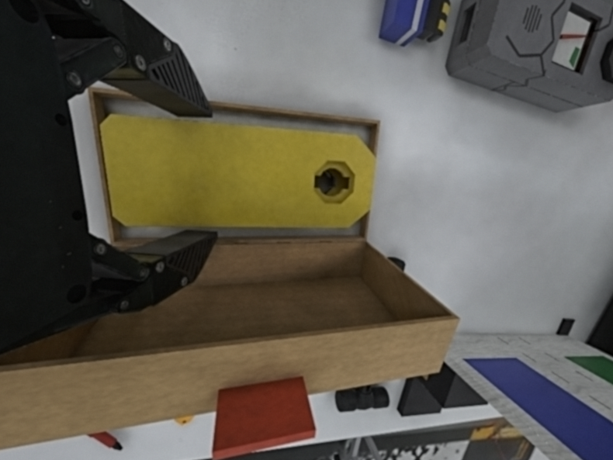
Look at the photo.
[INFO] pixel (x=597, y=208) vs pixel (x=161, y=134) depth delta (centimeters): 20.0
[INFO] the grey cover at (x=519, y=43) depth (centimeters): 20.9
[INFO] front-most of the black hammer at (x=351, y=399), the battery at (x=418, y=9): battery
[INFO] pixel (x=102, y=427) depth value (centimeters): 10.5
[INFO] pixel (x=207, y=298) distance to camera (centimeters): 19.9
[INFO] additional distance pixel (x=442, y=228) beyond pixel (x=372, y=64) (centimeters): 6.4
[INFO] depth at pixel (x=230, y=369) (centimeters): 11.1
